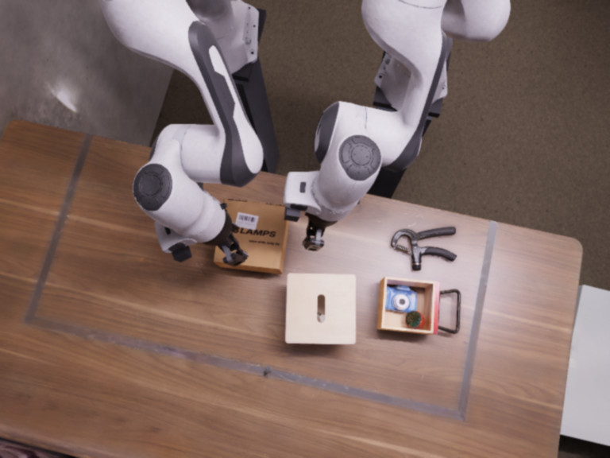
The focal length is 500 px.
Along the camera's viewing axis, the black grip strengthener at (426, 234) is 1196 millimeters out.
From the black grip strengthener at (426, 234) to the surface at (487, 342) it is 284 millimeters.
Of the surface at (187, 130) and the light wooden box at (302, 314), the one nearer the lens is the surface at (187, 130).
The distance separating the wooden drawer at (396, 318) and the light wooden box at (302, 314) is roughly 243 millimeters.
